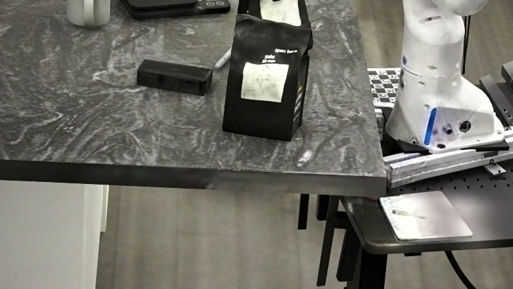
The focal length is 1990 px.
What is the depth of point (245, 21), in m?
3.27
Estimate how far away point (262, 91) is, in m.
3.30
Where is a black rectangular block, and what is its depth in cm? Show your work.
Location: (182, 79)
Opposite edges: (136, 70), (210, 83)
Apparent size = sqrt((210 - 136)**2 + (83 - 70)**2) = 75 px
Actual size ~ 13.0 cm
Distance from the camera = focal length * actual size / apparent size = 1990 * 13.0 / 75 = 344.9 cm
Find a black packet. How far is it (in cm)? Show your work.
Location: (258, 56)
Opposite edges: (259, 137), (274, 21)
Apparent size = sqrt((274 - 259)**2 + (137 - 21)**2) = 117 px
Actual size ~ 20.2 cm
Distance from the camera = focal length * actual size / apparent size = 1990 * 20.2 / 117 = 343.6 cm
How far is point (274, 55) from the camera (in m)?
3.29
